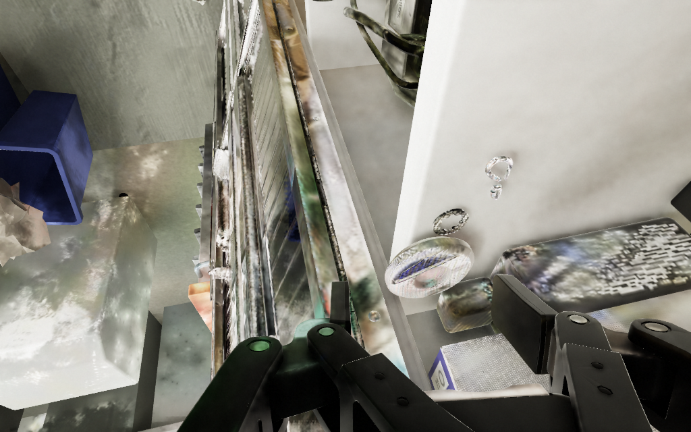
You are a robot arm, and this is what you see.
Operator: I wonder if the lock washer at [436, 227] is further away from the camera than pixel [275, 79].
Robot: Nope
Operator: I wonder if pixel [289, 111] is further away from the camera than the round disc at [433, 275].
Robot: Yep
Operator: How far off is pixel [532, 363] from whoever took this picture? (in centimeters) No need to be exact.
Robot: 13 centimeters
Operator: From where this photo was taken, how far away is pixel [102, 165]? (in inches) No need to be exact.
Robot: 65 inches
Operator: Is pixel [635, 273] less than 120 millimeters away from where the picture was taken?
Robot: Nope
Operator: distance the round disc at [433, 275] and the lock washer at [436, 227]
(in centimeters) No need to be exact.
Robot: 3 centimeters
